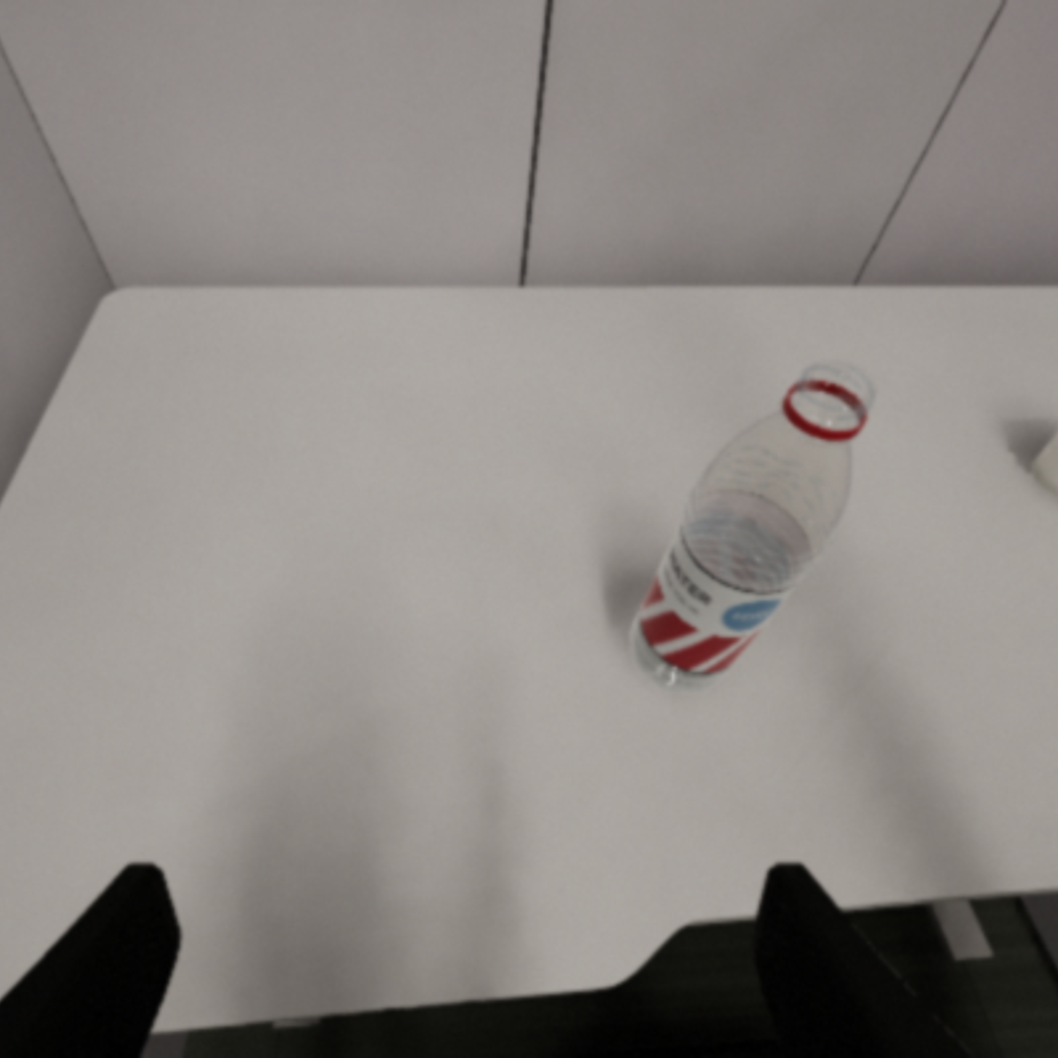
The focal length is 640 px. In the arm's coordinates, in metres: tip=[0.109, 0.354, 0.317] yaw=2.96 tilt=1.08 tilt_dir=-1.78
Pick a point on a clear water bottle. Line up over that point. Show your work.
Clear water bottle: pixel (794, 480)
Where the gripper would land: (454, 977)
Offset right in the picture: about 0.129 m
Offset up in the picture: about 0.155 m
Picture right, in the arm's axes = (cos(yaw), sin(yaw)) = (cos(2.96), sin(2.96)) = (-0.984, 0.181)
Picture up, in the arm's axes = (-sin(yaw), cos(yaw)) = (-0.181, -0.984)
Move = offset right * picture right + offset up * picture up = 0.129 * (-0.984, 0.181) + 0.155 * (-0.181, -0.984) = (-0.155, -0.129) m
Target = tip + move = (0.109, 0.354) + (-0.155, -0.129) = (-0.046, 0.225) m
Distance to move = sqrt((-0.155)^2 + (-0.129)^2) = 0.202 m
Already lined up (within 0.02 m)? 0.202 >= 0.02, so no
